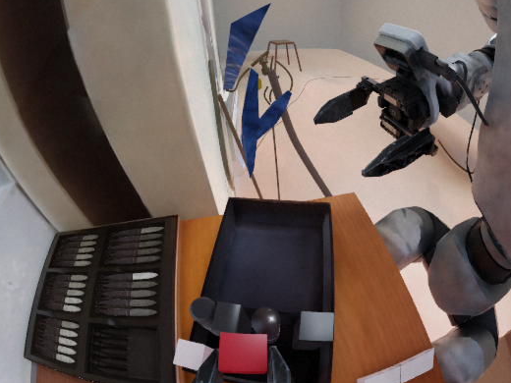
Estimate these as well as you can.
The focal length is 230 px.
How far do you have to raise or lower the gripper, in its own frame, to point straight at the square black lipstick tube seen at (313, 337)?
You'd move 3.6 centimeters down.
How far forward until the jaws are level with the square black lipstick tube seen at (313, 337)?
2.7 centimeters more.
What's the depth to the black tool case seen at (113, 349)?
Roughly 16.7 centimeters.
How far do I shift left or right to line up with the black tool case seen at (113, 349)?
Just about 15.0 centimeters left.
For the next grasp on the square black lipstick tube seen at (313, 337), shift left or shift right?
Right, that's it.
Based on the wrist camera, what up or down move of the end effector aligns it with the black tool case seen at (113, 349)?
11.0 centimeters down relative to the gripper axis.
